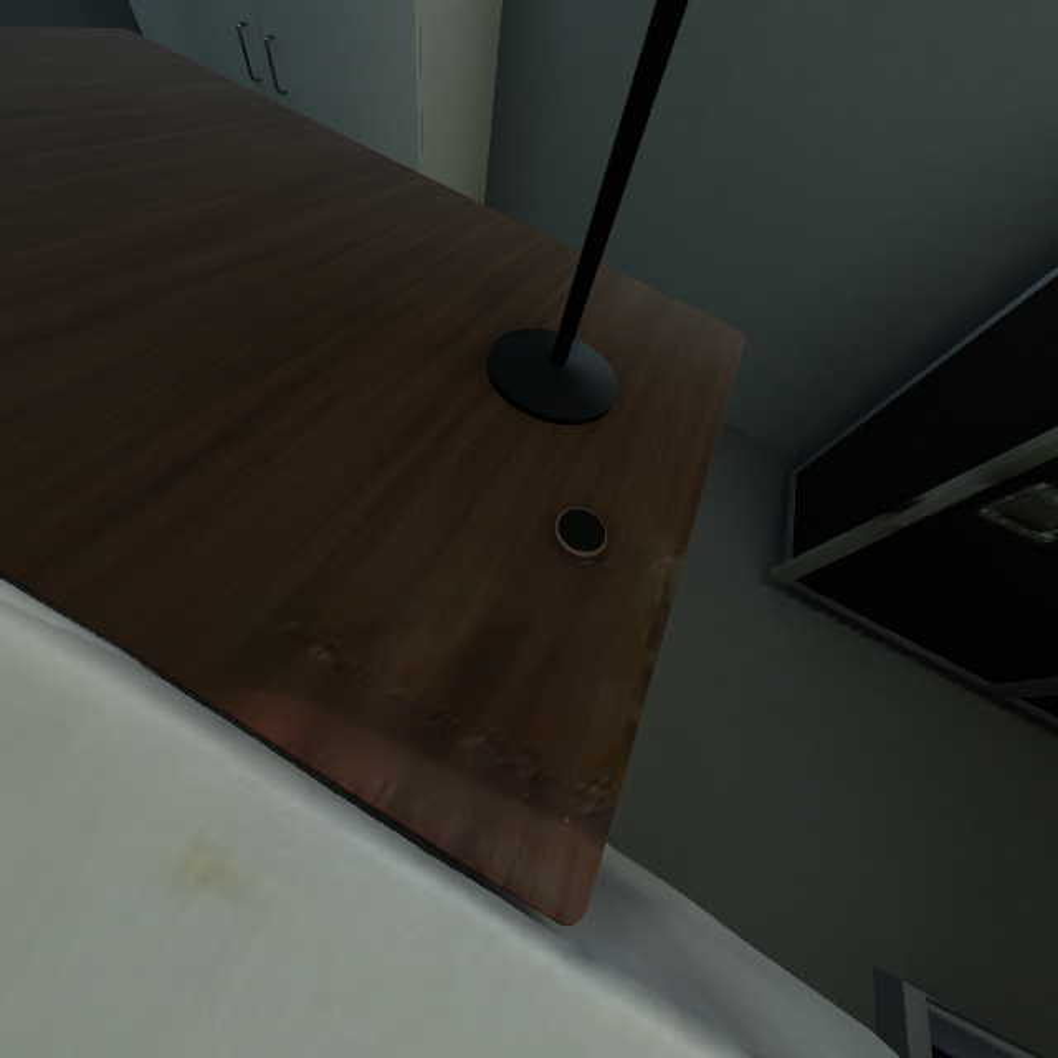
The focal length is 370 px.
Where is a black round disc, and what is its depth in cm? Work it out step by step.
Pixel: (589, 531)
Opposite edges: (554, 532), (606, 532)
Apparent span = 606 - 554 = 52 px
Real span: about 4.5 cm
Depth = focal length * real span / apparent span = 370 * 4.5 / 52 = 32.0 cm
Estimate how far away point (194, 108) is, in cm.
55.2
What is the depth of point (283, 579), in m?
0.244
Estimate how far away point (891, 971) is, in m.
0.798
